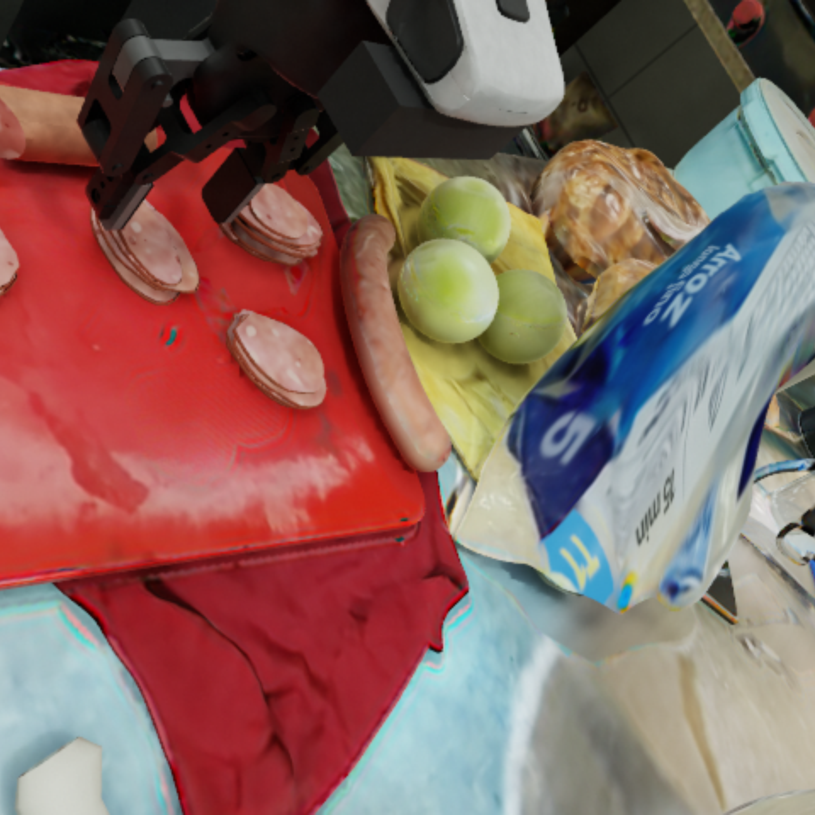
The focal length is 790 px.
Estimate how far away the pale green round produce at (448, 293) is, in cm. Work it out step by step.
Physical span ≈ 7.1 cm
Edges: (448, 239), (448, 342)
Span in the image = 342 − 239 = 103 px
Distance from the camera = focal length × physical span ÷ span in the image = 790 × 7.1 ÷ 103 = 54.5 cm
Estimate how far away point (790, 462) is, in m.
0.654
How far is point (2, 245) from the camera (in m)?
0.350
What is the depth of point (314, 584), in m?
0.406
